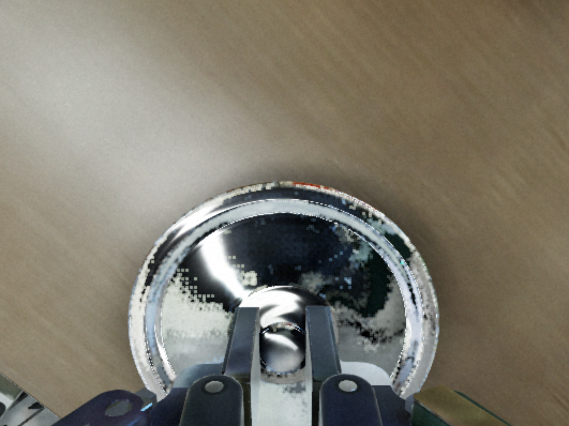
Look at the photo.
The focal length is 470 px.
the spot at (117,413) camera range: 9.5 centimetres
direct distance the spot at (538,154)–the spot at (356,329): 8.3 centimetres
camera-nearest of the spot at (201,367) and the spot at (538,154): The spot at (201,367)
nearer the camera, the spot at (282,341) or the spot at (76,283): The spot at (282,341)
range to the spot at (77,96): 15.5 centimetres
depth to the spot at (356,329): 15.1 centimetres
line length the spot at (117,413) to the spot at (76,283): 8.9 centimetres
